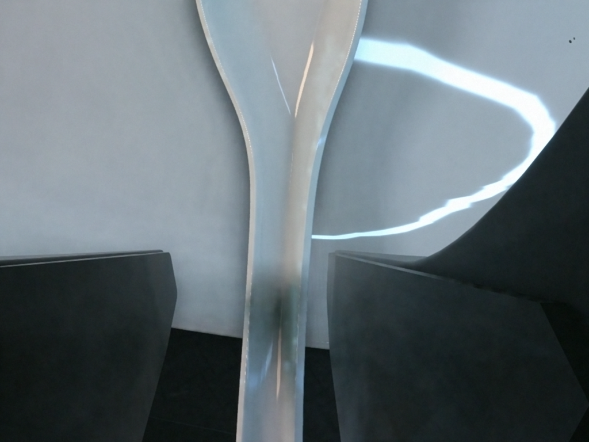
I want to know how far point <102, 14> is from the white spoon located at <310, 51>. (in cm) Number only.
5

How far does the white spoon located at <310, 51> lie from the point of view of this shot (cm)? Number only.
14

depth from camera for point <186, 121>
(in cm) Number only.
14

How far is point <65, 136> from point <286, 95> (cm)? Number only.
5

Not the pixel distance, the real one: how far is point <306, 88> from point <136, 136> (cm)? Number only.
4

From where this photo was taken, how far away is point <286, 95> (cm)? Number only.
14

